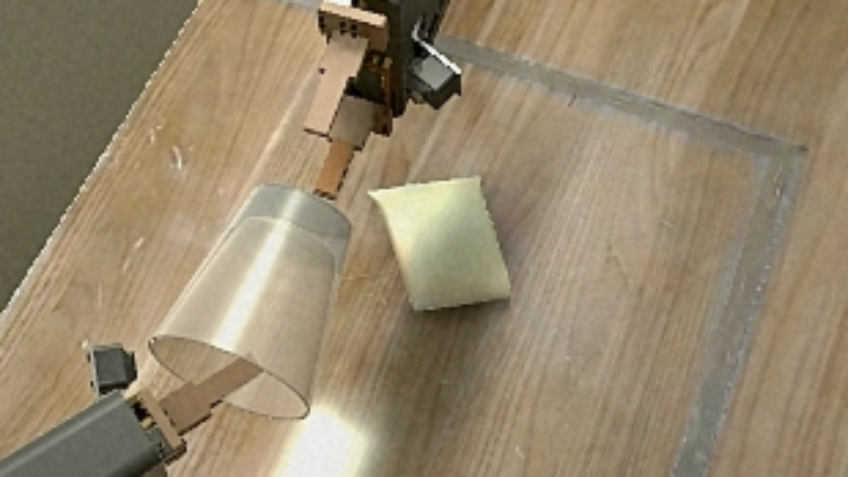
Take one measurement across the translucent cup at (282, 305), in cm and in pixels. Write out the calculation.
Actual size ≈ 7.5 cm
Edge pixels: (203, 263), (328, 329)
Size in the image = √((328 - 203)² + (329 - 263)²) = 141 px
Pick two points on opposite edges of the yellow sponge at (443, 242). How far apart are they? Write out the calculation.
Actual size ≈ 7.3 cm
Edge pixels: (397, 257), (493, 228)
Size in the image = √((493 - 397)² + (257 - 228)²) = 100 px
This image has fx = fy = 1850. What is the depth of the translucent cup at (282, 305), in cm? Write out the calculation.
Distance = focal length × actual size / size in the image = 1850 × 7.5 / 141 = 98.4 cm
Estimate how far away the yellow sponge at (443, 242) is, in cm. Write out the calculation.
Distance = focal length × actual size / size in the image = 1850 × 7.3 / 100 = 135.1 cm
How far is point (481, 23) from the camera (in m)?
1.454
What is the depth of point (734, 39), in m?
1.435
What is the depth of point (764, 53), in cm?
142.5
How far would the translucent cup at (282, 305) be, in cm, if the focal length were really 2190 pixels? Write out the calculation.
Distance = focal length × actual size / size in the image = 2190 × 7.5 / 141 = 116.5 cm
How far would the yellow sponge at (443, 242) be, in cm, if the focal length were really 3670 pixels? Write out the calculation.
Distance = focal length × actual size / size in the image = 3670 × 7.3 / 100 = 267.9 cm
